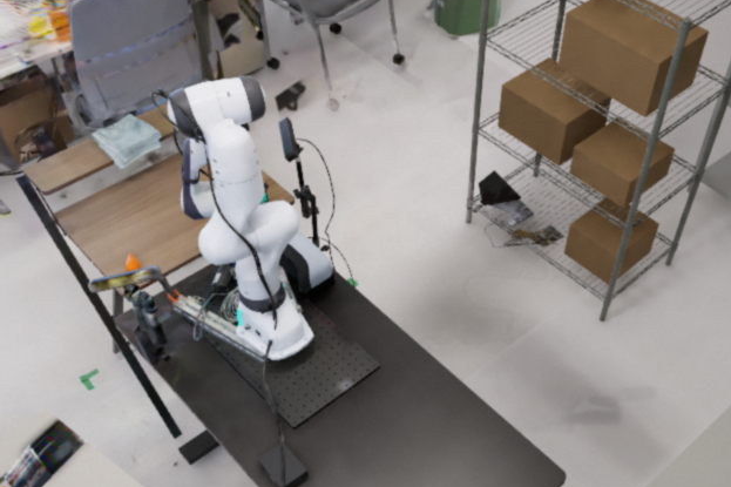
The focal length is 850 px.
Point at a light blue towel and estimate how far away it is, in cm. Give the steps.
Pixel: (135, 143)
Opposite edges: (105, 152), (152, 127)
Size in the image = √((152 - 105)² + (152 - 127)²) = 53 px
Physical size ≈ 16.9 cm
Distance from the camera = focal length · physical size / size in the image = 850 · 16.9 / 53 = 271.0 cm
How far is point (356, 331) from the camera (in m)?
2.45
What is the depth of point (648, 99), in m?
2.74
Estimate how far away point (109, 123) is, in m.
3.52
